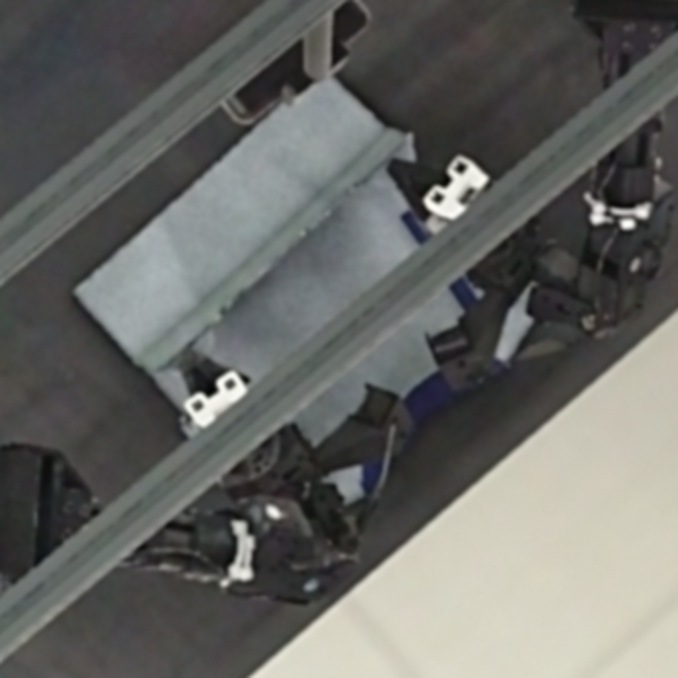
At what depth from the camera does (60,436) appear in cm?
235.7

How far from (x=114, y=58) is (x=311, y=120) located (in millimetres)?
179

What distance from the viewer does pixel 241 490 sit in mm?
2245

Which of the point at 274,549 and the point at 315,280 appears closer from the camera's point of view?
the point at 274,549

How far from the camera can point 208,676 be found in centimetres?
231.7

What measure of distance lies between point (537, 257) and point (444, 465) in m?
0.213

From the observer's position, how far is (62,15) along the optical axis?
2.423 metres

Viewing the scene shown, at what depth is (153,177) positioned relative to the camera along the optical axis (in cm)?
239.5

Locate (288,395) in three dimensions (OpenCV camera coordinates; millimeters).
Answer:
(-23, 26, 1322)

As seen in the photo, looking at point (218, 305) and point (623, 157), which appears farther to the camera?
point (218, 305)

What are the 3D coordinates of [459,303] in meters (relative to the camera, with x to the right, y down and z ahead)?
(0.099, -0.030, 2.359)

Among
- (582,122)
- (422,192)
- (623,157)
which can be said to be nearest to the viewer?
(582,122)

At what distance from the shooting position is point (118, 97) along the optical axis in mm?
2408

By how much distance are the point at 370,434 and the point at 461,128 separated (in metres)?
0.329

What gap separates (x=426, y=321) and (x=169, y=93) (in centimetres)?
102.5

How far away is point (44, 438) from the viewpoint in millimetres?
2357

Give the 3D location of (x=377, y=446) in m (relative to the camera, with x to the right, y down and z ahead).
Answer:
(0.029, 0.084, 2.214)

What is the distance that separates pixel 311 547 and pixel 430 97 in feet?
1.516

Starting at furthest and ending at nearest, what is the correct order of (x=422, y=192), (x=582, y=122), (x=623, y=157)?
(x=422, y=192) > (x=623, y=157) > (x=582, y=122)

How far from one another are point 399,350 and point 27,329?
0.311 m

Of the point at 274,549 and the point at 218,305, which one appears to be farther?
the point at 218,305

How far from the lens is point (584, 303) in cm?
219.5

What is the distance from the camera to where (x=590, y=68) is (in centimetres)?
240.0
